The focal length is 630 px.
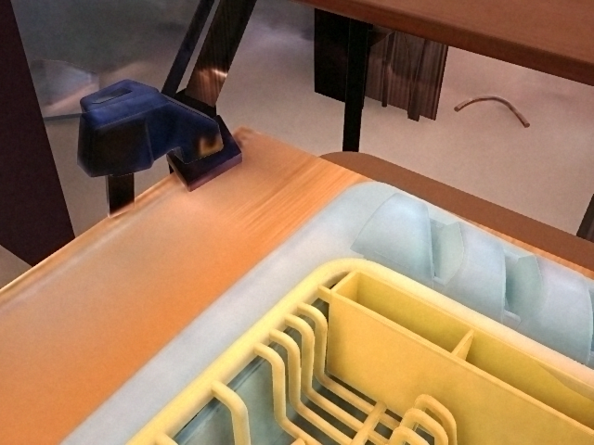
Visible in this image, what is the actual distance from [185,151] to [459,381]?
25.9cm

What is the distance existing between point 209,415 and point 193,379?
0.59 inches

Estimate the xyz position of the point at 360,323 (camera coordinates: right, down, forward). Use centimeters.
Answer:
(2.4, 3.8, 24.2)

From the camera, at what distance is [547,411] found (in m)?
0.207

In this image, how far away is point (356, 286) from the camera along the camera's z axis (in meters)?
0.258

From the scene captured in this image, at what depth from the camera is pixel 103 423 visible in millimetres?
211

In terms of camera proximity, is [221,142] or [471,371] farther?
[221,142]

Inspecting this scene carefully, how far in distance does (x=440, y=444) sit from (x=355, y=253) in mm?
87

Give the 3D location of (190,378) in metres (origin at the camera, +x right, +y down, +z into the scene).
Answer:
(-0.038, 0.055, 0.224)

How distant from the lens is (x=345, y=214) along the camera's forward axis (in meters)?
0.293

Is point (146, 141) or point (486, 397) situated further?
point (146, 141)

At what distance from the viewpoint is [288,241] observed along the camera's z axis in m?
0.280

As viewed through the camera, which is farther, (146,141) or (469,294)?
(146,141)

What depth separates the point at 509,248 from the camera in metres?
0.274

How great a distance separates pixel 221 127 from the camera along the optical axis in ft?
1.595

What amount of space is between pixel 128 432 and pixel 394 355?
0.099m

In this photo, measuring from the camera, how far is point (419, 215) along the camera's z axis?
0.262m
